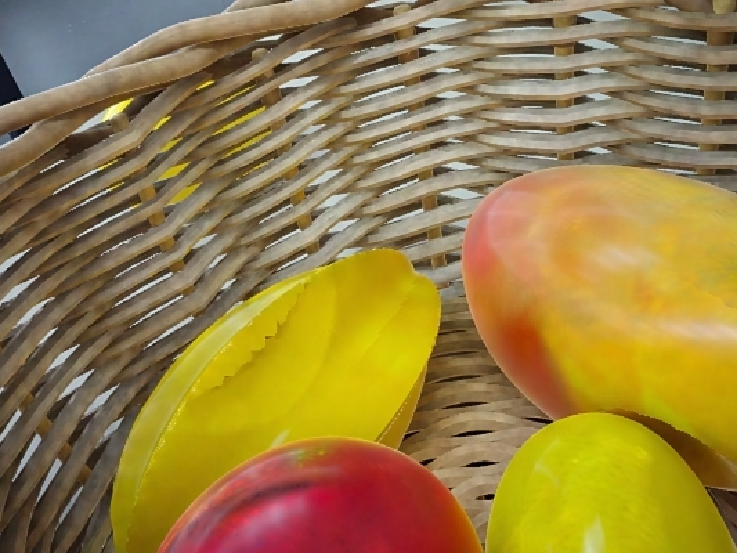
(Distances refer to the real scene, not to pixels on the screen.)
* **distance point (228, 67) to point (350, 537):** 0.112 m
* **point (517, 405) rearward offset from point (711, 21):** 0.040 m
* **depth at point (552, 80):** 0.175 m
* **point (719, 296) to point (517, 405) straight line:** 0.071 m
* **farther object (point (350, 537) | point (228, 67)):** point (228, 67)
